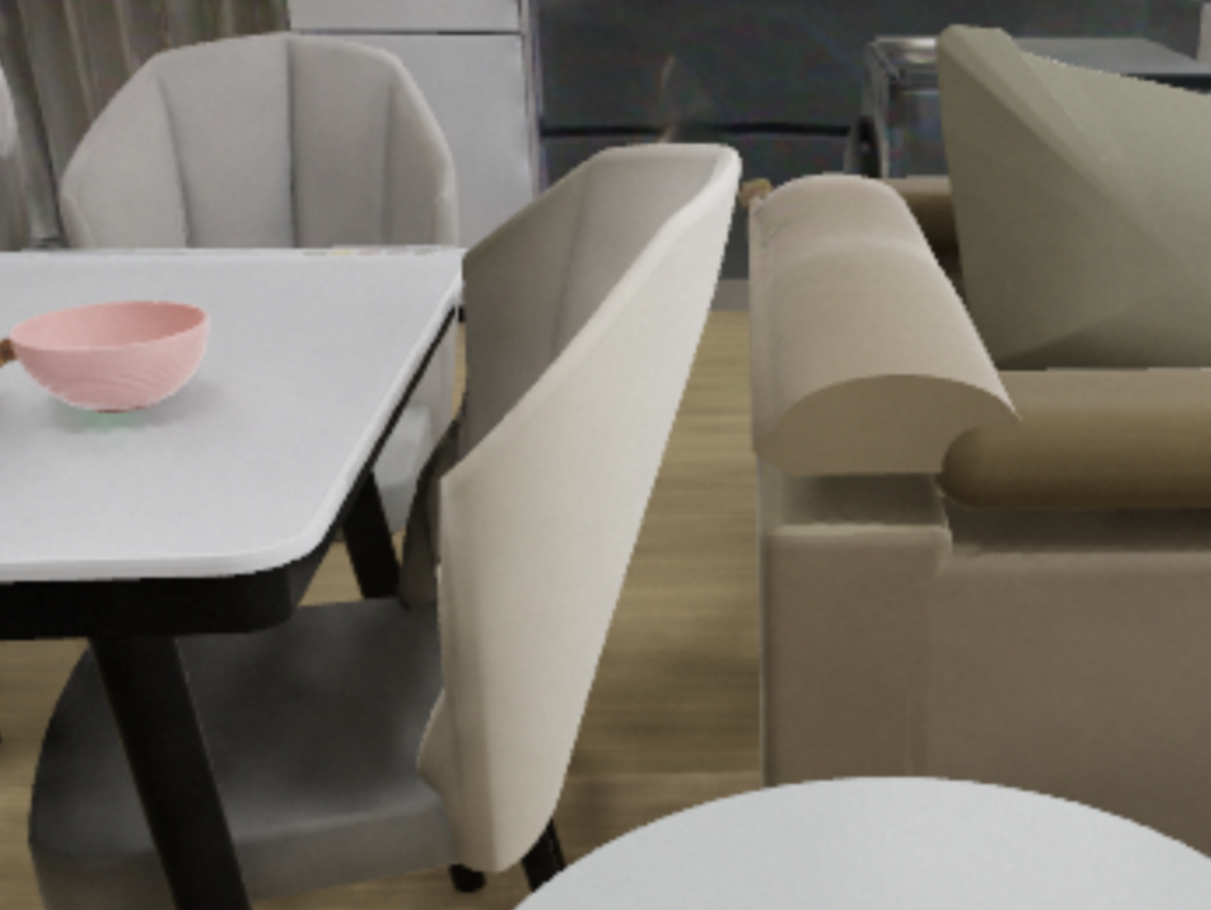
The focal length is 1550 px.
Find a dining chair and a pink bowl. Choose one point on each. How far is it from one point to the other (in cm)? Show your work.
Dining chair: pixel (474, 698), depth ≈ 108.2 cm
Pink bowl: pixel (131, 337), depth ≈ 116.7 cm
Difference in the image plane ≈ 38.1 cm
Depth difference = 116.7 − 108.2 = 8.5 cm
Straight-line distance = √(difference in the image plane² + depth difference²) = √(38.1² + 8.5²) = 39.0 cm
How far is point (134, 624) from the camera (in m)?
0.915
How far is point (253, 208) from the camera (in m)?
2.022
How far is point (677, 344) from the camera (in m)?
1.125
